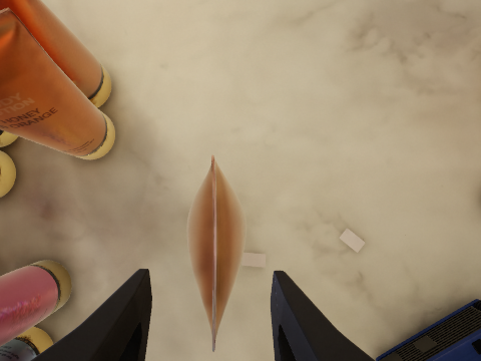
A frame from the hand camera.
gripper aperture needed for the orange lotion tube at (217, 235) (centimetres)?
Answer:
about 2.7 cm
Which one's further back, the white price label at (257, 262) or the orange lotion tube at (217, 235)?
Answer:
the white price label
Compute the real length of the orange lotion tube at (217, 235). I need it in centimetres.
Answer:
about 6.9 cm
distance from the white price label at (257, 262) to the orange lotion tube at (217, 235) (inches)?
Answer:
about 7.7 in
